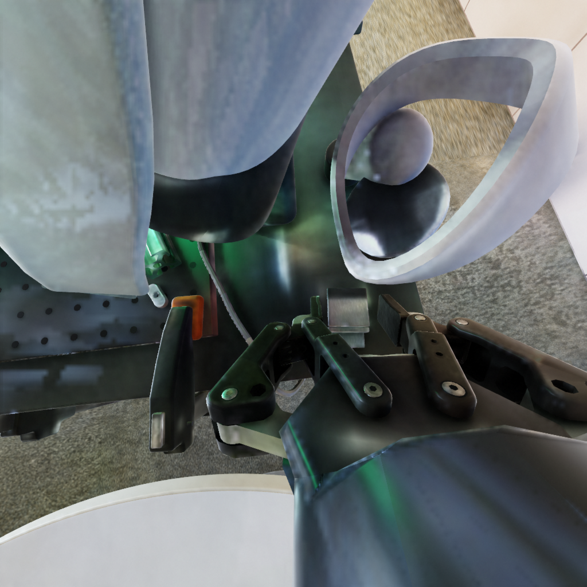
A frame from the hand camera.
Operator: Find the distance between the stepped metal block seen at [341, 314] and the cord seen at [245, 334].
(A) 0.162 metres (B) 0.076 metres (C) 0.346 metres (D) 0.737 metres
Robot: (B) 0.076 metres
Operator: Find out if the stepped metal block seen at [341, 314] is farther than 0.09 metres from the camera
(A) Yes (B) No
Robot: (A) Yes
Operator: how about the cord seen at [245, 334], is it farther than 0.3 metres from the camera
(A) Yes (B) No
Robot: (B) No
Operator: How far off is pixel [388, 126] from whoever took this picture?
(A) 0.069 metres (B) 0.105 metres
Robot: (B) 0.105 metres
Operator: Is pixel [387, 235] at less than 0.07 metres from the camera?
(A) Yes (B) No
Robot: (B) No
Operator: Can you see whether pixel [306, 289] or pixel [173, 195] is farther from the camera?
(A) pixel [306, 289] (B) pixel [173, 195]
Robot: (A) pixel [306, 289]
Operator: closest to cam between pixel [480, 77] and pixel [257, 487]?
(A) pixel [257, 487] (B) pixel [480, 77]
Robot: (B) pixel [480, 77]
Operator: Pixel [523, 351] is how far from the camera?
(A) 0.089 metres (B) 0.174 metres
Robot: (A) 0.089 metres
